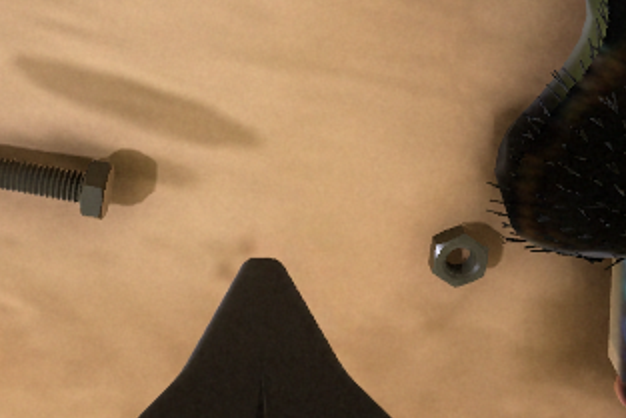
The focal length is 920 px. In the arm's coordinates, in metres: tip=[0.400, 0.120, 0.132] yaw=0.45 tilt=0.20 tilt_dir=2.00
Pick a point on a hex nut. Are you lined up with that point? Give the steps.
Hex nut: pixel (451, 273)
Where the gripper would land: (261, 152)
Gap right in the picture ≈ 0.035 m
Gap up in the picture ≈ -0.024 m
Picture right, in the arm's axes = (cos(yaw), sin(yaw)) = (cos(0.45), sin(0.45)) = (0.900, 0.435)
Picture up, in the arm's axes = (-sin(yaw), cos(yaw)) = (-0.435, 0.900)
Move = gap right × picture right + gap up × picture up = 0.035 × (0.900, 0.435) + (-0.024) × (-0.435, 0.900) = (0.042, -0.006) m
Goal = tip + move = (0.400, 0.120) + (0.042, -0.006) = (0.442, 0.114) m
Distance to move = √(0.042² + (-0.006)²) = 0.042 m
Lined up (within 0.02 m)? 0.042 ≥ 0.02, so no
